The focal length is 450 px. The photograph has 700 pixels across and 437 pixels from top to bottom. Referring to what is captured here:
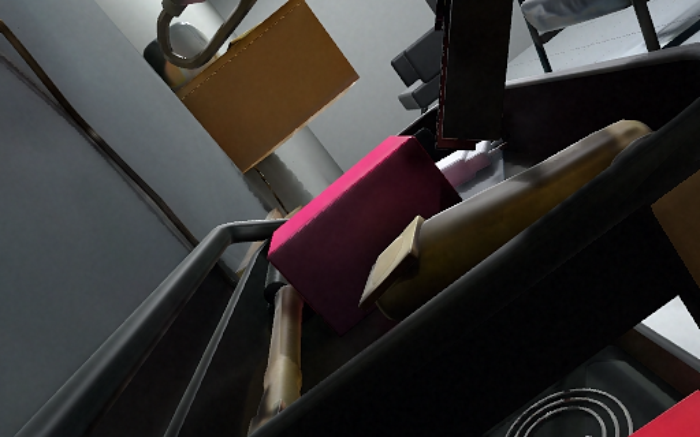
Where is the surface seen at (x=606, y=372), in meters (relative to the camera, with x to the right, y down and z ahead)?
(0.282, 0.169, 0.499)

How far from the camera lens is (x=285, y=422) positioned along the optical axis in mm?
139

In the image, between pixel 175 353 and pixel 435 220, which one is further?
pixel 175 353

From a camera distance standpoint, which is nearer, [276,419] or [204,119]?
[276,419]

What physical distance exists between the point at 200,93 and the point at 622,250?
82.8 cm

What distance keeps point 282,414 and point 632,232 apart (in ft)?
0.401

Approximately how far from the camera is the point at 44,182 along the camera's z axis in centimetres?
31.1

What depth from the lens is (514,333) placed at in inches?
5.69

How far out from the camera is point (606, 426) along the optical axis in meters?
0.449

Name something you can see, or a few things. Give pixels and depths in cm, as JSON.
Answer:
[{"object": "cord", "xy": [174, 219], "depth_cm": 43.0}]

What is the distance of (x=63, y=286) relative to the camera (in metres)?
0.262

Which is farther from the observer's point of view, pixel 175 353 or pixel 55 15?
pixel 55 15

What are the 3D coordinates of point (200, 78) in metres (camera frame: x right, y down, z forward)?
(-0.276, -0.259, 0.839)

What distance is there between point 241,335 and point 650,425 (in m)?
0.324

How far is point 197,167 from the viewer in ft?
2.045

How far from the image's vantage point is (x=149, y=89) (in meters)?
0.675

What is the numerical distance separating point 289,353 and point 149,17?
1.377 m

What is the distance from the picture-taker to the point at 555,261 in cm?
13.2
